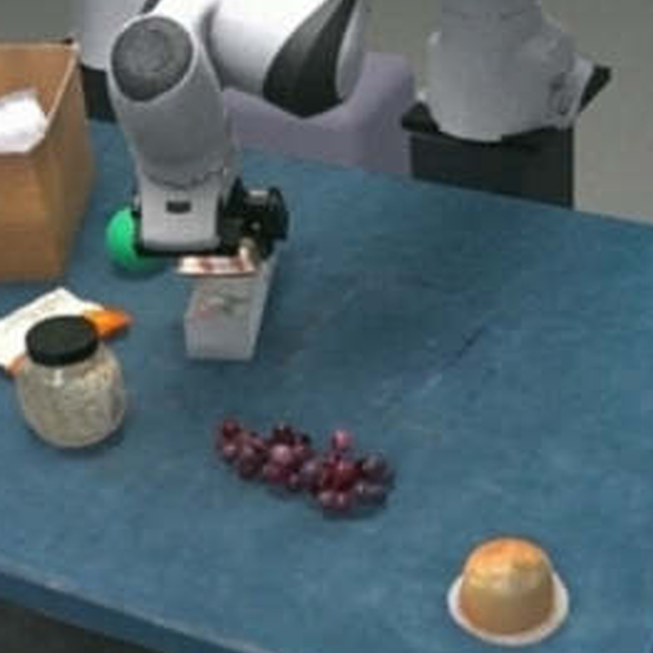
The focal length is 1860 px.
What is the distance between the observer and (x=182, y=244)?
61.57 inches

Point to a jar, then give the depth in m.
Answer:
(93,408), 1.610 m

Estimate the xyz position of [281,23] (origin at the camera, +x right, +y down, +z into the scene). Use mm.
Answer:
(-36, -243, 1493)

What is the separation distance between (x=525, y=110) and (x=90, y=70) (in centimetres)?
58.0

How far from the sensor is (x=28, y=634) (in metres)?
2.56

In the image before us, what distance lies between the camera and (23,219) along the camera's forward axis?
72.46 inches

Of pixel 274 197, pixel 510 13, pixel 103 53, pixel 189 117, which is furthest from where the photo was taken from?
pixel 103 53

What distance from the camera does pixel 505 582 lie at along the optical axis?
54.94 inches

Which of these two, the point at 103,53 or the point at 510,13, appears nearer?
the point at 510,13

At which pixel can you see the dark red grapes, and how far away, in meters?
(336, 480), 1.539 meters

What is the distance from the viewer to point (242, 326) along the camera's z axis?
172.6 centimetres

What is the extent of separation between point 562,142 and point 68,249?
23.43 inches

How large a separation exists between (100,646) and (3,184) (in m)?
0.92

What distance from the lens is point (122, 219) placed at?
1.86 meters

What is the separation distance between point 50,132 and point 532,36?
1.791 ft

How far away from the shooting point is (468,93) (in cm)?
205.0

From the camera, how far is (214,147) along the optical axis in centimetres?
154.5

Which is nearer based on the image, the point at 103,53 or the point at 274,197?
the point at 274,197

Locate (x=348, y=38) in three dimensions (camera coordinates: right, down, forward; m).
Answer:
(0.018, -0.232, 1.499)
